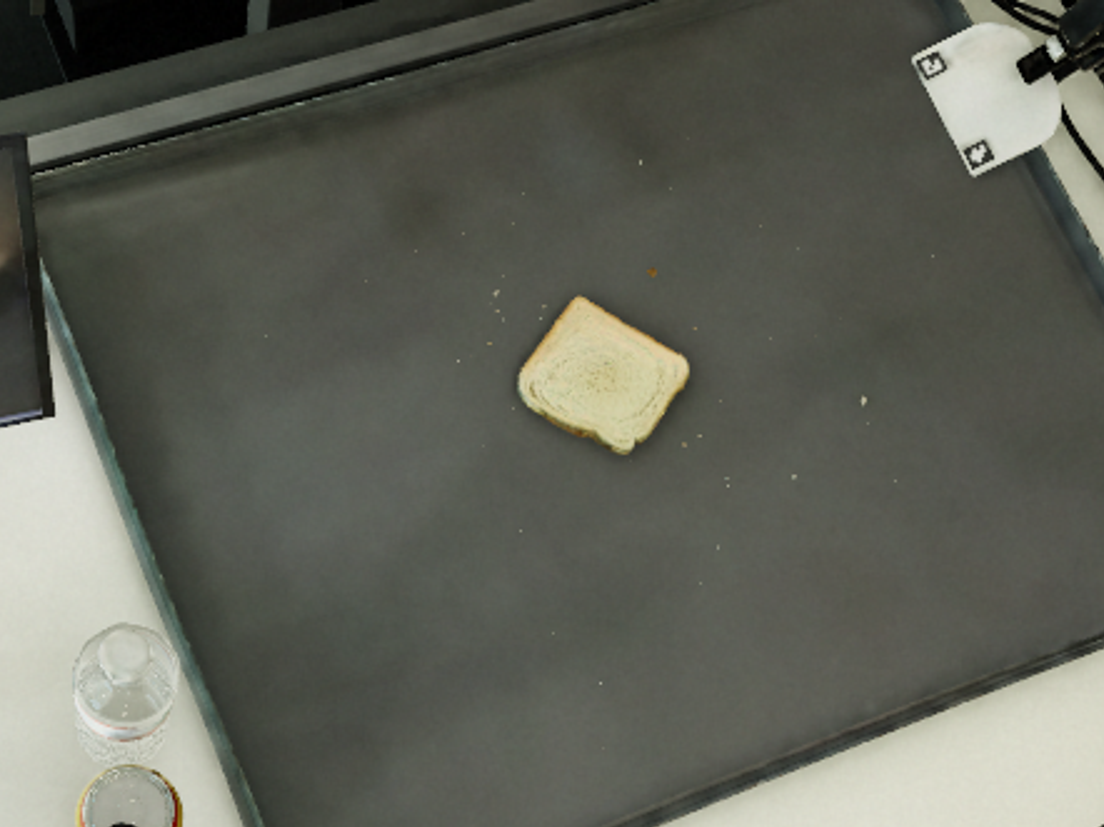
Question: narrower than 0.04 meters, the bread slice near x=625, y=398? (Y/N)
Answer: N

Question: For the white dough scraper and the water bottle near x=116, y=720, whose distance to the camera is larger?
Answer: white dough scraper

